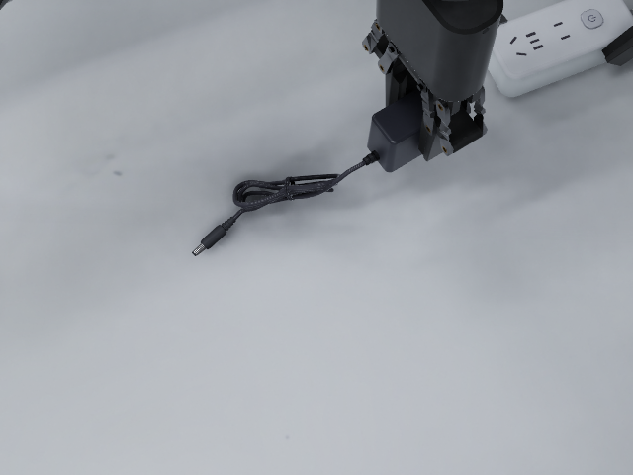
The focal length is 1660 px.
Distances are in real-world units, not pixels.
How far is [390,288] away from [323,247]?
0.06 m

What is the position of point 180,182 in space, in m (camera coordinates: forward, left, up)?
(1.283, 0.105, 0.042)

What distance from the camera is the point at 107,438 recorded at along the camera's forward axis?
119.9 centimetres

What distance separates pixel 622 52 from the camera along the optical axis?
4.264 feet

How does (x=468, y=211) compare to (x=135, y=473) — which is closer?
(x=135, y=473)

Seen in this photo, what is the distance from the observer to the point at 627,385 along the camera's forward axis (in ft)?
4.02

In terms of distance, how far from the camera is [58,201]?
4.178 ft

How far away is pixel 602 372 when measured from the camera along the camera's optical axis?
123.0 centimetres

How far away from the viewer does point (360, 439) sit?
1204 millimetres

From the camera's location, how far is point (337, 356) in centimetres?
122.9

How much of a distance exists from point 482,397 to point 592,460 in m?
0.09

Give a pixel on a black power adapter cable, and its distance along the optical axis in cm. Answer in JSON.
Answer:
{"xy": [291, 191], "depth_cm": 124.8}

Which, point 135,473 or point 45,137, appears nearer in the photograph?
point 135,473

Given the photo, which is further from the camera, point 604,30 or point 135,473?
point 604,30

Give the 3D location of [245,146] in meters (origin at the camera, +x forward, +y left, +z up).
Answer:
(1.297, 0.055, 0.071)

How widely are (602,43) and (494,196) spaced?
15.1cm

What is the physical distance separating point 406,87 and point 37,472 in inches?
15.08

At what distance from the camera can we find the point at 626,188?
129.2 cm
